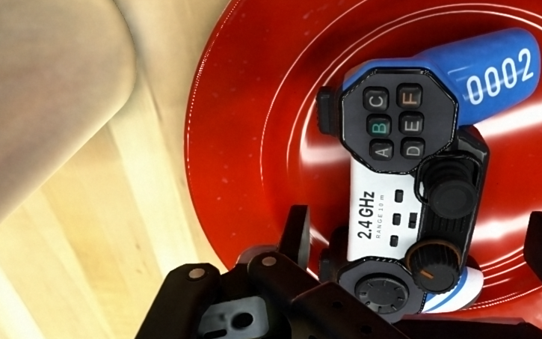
From this vantage point, how far off is the video game controller @ (400, 149)?
~0.149 m

Between point (63, 38) and point (504, 222), which is at greater depth?
point (504, 222)

Please tell me whether point (0, 53) or point (487, 0) is farther from the camera.
point (487, 0)

Quick check: how far is point (188, 151) from the video game controller @ (400, 149)?
~0.096 m

Note to self: check how much farther point (136, 206) is from the camera than point (188, 151).
~0.057 m

Does the gap between the lens and point (196, 133) exceed 0.31 m?
no

For the log: distance between point (504, 222) and point (196, 133)?
~0.172 m

